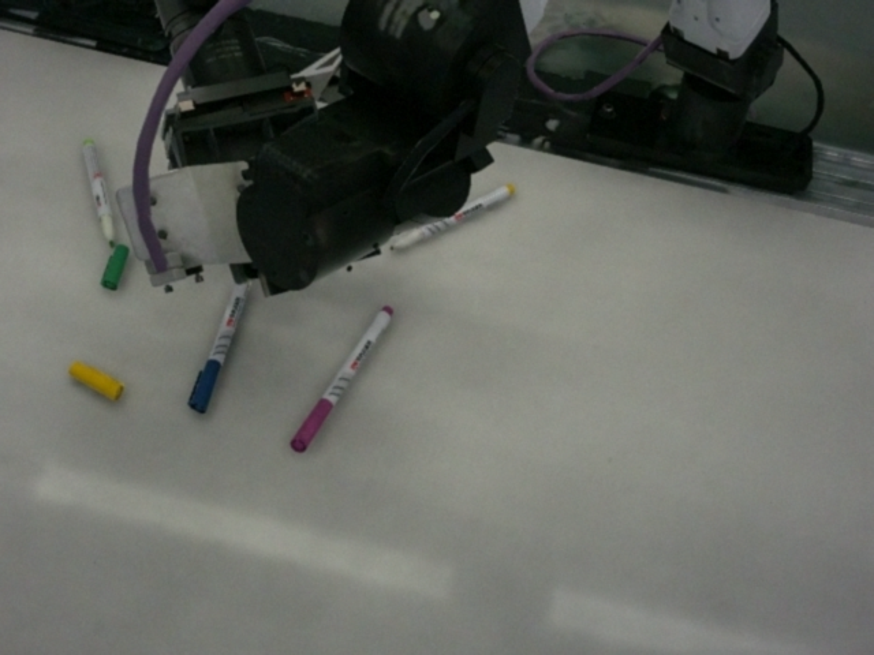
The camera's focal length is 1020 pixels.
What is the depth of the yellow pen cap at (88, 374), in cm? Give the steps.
True size ≈ 4.1 cm
Edges: (71, 365), (121, 393)
Size in the image = √((121 − 71)² + (393 − 365)²) = 57 px
Depth = focal length × true size ÷ size in the image = 1020 × 4.1 ÷ 57 = 73.4 cm
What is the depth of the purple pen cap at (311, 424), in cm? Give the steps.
True size ≈ 4.2 cm
Edges: (295, 450), (328, 400)
Size in the image = √((328 − 295)² + (450 − 400)²) = 60 px
Depth = focal length × true size ÷ size in the image = 1020 × 4.2 ÷ 60 = 71.4 cm
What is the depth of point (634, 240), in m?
0.846
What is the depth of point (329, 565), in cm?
62.5
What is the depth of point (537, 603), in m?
0.617
